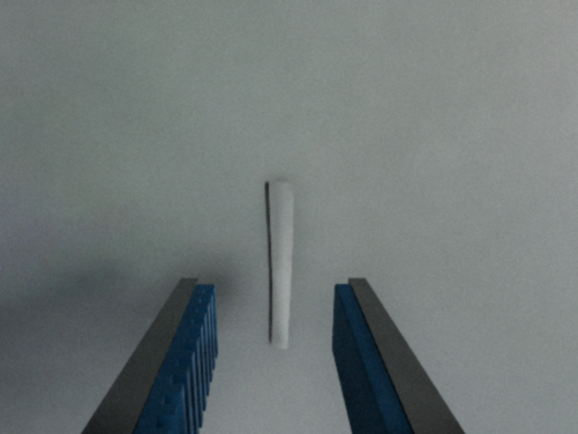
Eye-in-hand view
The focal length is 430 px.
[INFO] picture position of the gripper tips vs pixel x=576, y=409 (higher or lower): higher
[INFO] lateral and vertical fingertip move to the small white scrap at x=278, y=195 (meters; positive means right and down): [+0.001, -0.020]
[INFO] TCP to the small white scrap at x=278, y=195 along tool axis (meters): 0.028
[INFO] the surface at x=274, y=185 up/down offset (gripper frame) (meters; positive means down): -0.023
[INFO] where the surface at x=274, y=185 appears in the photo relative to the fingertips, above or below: above
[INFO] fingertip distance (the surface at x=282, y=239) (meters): 0.029
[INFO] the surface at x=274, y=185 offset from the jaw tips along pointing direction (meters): 0.028
